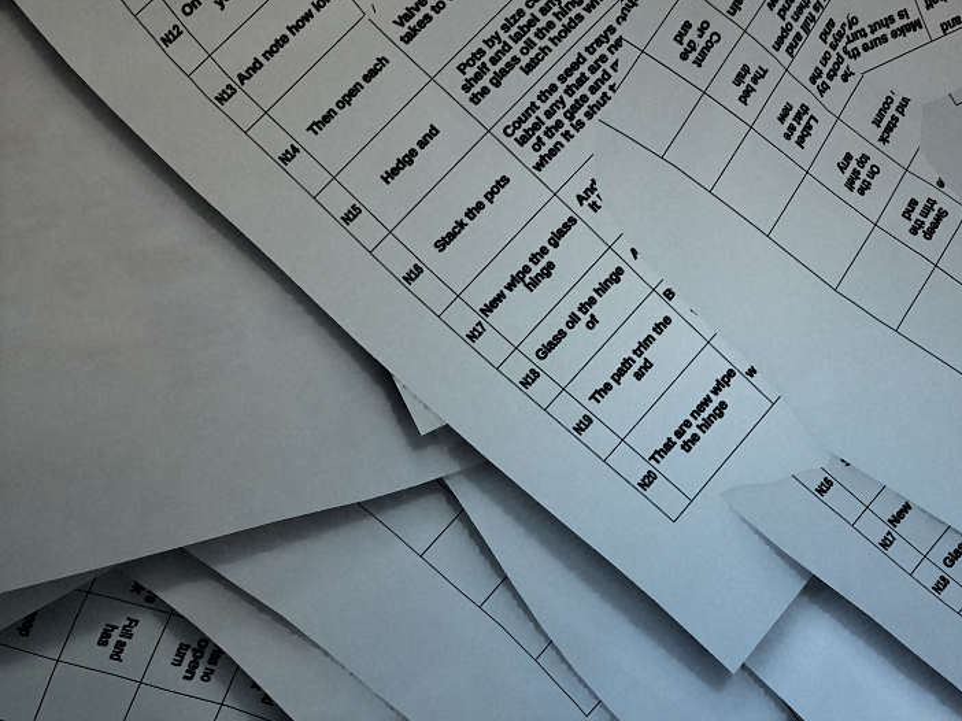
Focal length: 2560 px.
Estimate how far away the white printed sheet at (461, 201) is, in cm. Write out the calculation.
Real size ≈ 8.4 cm
Opposite edges: (343, 328), (622, 30)
Size in pixels = √((622 − 343)² + (328 − 30)²) = 408 px
Distance = focal length × real size / size in pixels = 2560 × 8.4 / 408 = 52.7 cm
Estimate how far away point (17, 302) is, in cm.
46.9
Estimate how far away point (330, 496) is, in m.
0.493
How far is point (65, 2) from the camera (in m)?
0.487
